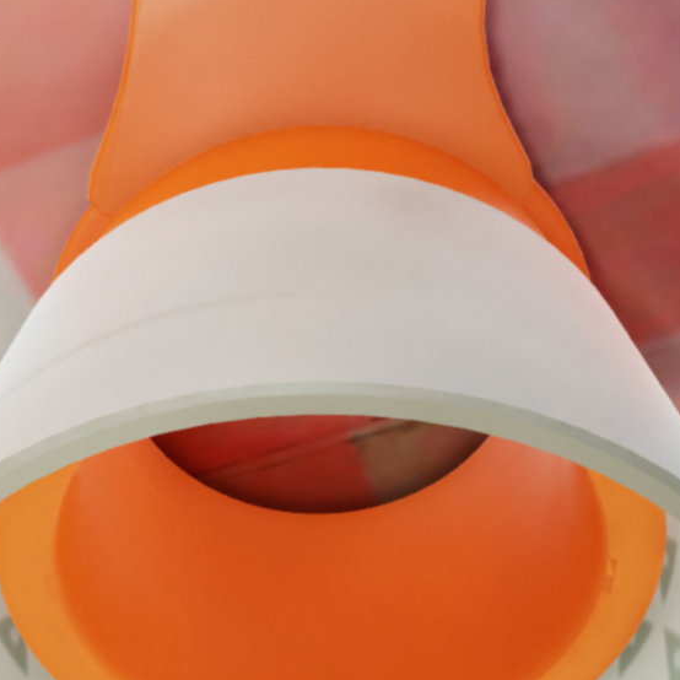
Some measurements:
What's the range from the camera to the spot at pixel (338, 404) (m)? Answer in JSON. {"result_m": 0.059}
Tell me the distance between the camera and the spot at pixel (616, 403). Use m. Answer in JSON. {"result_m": 0.067}
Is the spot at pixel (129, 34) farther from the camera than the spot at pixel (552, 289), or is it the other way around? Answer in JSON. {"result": "spot at pixel (129, 34)"}
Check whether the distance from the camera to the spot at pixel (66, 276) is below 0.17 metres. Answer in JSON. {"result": true}
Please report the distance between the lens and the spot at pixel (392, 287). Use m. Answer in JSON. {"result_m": 0.071}
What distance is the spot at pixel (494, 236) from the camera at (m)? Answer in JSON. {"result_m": 0.090}
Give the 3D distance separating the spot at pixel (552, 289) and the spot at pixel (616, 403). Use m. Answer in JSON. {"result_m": 0.019}
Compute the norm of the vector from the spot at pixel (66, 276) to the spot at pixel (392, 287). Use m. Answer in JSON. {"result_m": 0.041}
